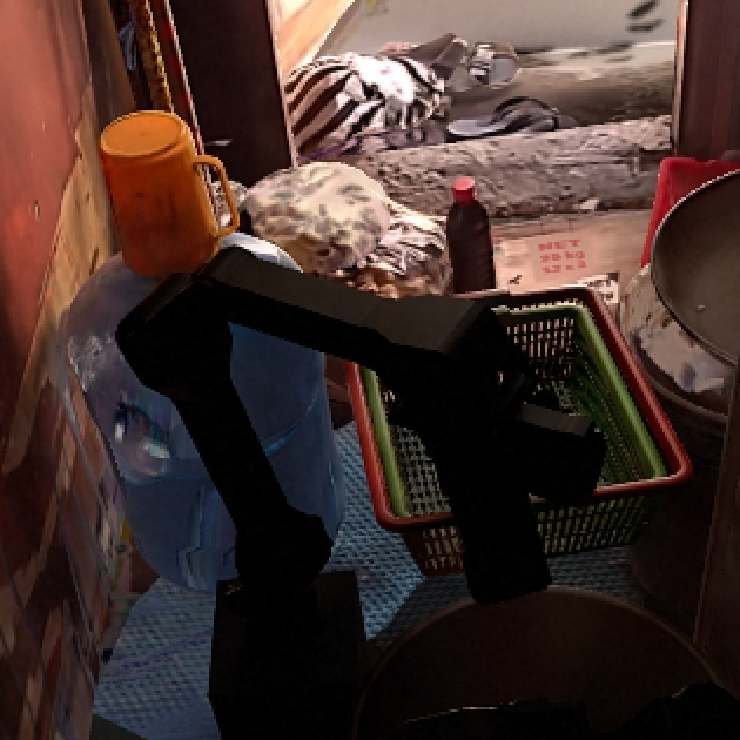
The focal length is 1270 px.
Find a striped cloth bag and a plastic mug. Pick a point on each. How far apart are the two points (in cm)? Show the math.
Striped cloth bag: at (320, 102), depth ≈ 194.0 cm
Plastic mug: at (158, 179), depth ≈ 117.4 cm
Difference across the image ≈ 33.5 cm
Depth difference = 194.0 - 117.4 = 76.6 cm
Total distance = √(difference across the image² + depth difference²) = √(33.5² + 76.6²) = 83.6 cm
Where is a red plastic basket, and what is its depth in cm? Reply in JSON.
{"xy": [595, 299], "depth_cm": 126.9}
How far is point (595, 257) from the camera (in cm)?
190.8
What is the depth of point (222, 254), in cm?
90.9
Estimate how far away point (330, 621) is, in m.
1.24
